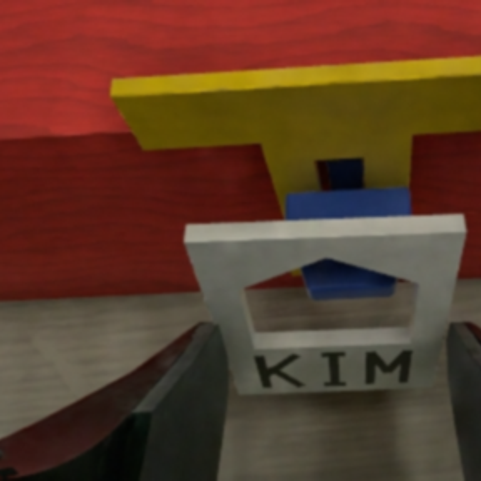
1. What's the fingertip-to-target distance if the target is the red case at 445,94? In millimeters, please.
53
